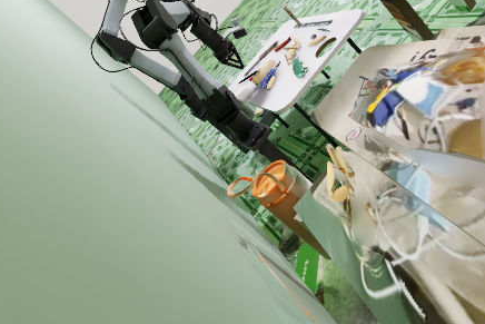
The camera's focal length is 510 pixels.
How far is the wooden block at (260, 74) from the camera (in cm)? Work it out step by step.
Actual span ≈ 10.4 cm
Edge pixels: (253, 83), (272, 60)
Span in pixels = √((272 - 253)² + (83 - 60)²) = 30 px
Depth = focal length × actual span / span in pixels = 510 × 10.4 / 30 = 176.8 cm
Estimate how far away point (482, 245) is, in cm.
69.5
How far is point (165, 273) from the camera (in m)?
0.52
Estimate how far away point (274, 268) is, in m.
1.09
